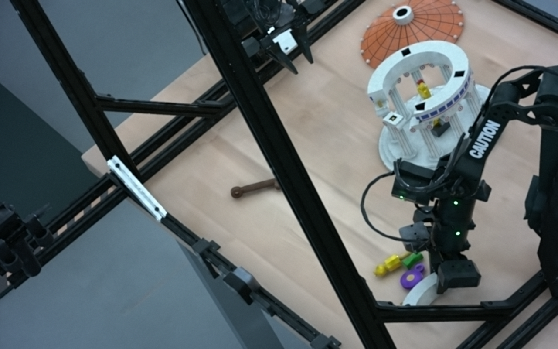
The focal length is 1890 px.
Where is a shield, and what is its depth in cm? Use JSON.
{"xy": [408, 279], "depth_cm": 312.1}
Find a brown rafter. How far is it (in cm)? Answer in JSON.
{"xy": [270, 181], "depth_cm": 341.8}
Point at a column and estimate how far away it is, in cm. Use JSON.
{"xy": [410, 152], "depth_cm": 330.4}
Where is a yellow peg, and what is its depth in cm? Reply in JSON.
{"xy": [388, 265], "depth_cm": 315.0}
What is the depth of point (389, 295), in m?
3.13
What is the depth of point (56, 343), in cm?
464.0
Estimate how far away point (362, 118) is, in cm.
346.5
